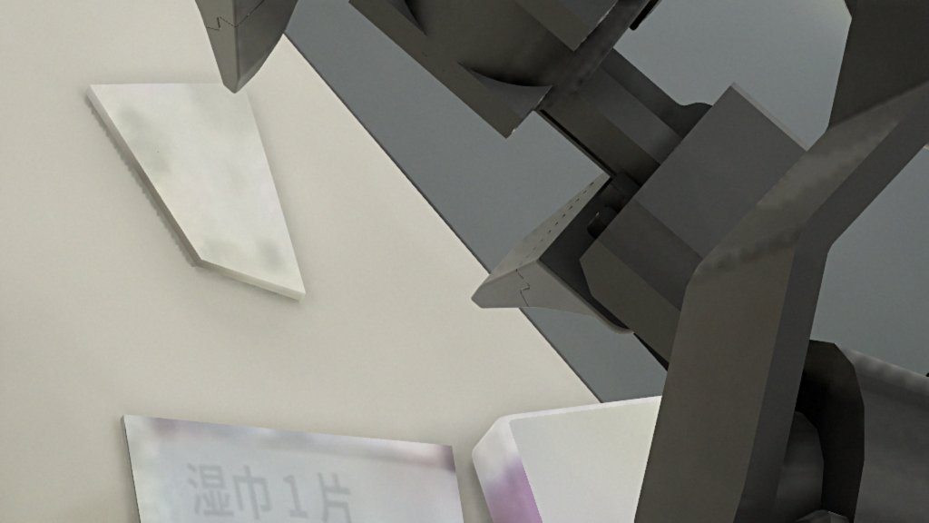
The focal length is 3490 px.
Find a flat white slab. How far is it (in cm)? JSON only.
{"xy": [191, 140], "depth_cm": 99.9}
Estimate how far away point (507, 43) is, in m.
0.778
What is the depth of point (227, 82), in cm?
88.4
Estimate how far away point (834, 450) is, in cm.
48.1
